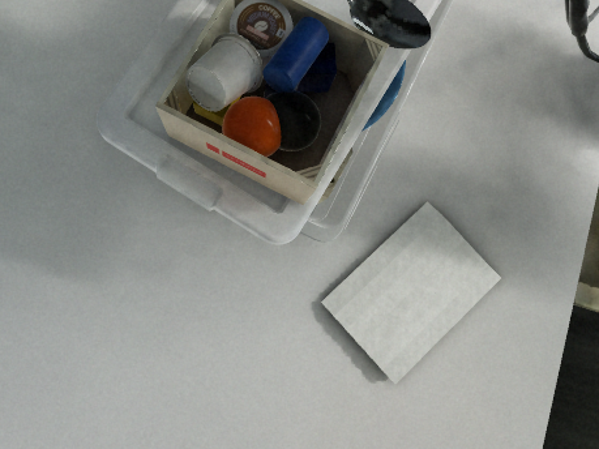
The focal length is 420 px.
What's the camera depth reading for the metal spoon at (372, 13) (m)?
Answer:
About 0.359 m.
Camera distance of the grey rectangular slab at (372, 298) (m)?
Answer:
Estimated at 0.479 m.
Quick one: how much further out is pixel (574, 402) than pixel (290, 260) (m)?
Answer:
Roughly 1.152 m farther from the camera.
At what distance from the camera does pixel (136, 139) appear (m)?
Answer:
It's about 0.349 m away.
